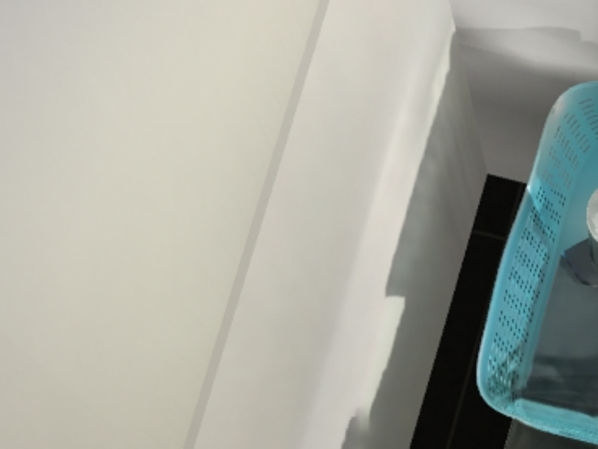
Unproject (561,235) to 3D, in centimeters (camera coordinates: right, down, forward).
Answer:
(20.6, 0.9, 199.1)

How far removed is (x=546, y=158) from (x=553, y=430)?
0.209 meters

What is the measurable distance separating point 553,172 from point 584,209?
5.6 cm

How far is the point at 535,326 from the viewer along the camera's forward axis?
197.6cm

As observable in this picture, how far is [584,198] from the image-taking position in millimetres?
1996

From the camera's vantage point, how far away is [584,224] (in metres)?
1.991

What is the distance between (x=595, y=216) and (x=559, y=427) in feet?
0.518

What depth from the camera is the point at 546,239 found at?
196.9 centimetres

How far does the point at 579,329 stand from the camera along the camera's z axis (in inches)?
77.12

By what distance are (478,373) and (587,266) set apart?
147 millimetres

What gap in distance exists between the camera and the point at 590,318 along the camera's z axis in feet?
6.437

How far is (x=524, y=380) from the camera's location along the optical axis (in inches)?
77.45

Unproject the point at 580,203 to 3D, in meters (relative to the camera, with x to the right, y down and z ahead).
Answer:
(0.222, -0.017, 1.996)

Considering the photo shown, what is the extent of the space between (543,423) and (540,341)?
0.318 feet

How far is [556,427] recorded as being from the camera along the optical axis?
1.865 metres

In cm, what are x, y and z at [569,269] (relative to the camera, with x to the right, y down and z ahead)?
(20.9, 3.5, 196.3)

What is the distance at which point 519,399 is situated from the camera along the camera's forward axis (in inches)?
77.13
